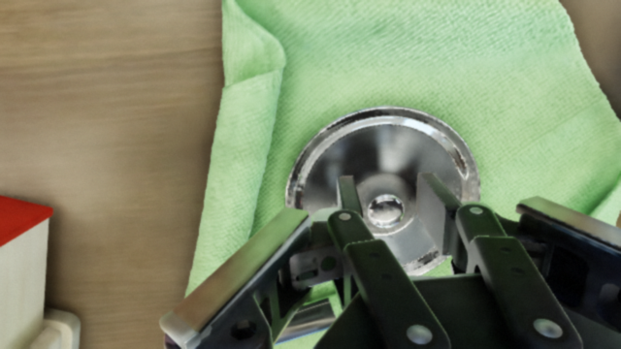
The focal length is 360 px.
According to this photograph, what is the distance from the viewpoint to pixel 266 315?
0.106 metres

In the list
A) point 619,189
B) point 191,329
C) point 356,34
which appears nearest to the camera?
point 191,329

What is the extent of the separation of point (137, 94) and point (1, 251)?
0.091 meters

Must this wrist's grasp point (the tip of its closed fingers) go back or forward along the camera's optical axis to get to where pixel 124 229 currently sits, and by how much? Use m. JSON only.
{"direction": "forward", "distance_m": 0.025}

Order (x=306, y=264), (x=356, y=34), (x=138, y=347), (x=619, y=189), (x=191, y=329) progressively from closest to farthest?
(x=191, y=329)
(x=306, y=264)
(x=356, y=34)
(x=619, y=189)
(x=138, y=347)

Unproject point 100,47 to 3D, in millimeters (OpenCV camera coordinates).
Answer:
(-95, -57, 163)

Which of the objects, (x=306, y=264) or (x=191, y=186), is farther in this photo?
(x=191, y=186)

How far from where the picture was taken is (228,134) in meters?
0.150

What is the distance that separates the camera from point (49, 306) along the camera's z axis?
21.6 centimetres

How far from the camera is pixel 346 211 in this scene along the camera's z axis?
12.8cm

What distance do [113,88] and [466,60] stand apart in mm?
163

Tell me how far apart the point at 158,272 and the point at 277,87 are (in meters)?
0.131

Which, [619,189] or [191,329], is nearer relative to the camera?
[191,329]

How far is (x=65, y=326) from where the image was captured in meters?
0.208

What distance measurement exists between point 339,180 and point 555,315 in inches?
3.90

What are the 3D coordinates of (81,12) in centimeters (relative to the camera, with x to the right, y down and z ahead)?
(-10.1, -7.1, 15.8)

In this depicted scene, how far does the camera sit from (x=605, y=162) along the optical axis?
176 millimetres

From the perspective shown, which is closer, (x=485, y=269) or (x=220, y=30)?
(x=485, y=269)

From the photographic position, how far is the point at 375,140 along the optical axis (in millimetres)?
171

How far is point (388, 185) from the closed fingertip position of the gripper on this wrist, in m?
0.007

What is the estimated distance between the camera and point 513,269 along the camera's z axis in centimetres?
8.8

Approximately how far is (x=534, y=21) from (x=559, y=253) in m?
0.093

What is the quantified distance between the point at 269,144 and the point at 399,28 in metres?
0.074

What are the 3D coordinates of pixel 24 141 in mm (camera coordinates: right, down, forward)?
(-142, -17, 179)

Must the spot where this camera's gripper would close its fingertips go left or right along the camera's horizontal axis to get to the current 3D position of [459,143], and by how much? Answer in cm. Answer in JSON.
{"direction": "right", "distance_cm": 3.5}

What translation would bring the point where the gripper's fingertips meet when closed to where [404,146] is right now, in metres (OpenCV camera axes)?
(0.010, -0.022, 0.001)

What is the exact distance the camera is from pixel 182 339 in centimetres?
7.4
